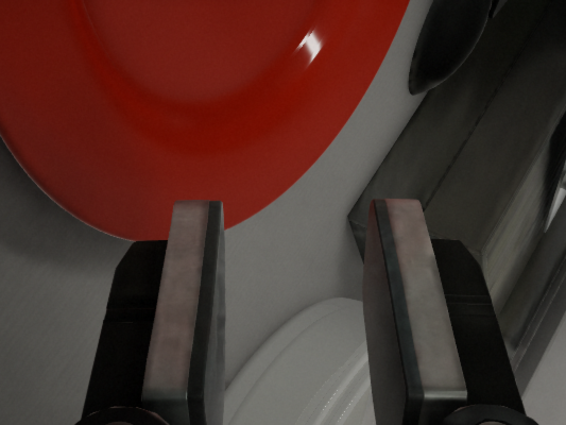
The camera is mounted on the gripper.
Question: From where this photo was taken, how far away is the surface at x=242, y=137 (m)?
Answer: about 0.325 m

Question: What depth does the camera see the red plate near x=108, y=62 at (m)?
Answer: about 0.259 m

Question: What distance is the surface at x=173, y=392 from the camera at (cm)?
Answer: about 8.5 cm

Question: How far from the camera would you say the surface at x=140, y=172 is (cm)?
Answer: about 27.4 cm

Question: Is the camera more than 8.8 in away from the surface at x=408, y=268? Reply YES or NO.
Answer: NO

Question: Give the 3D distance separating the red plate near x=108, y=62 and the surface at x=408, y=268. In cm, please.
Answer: about 18.3 cm

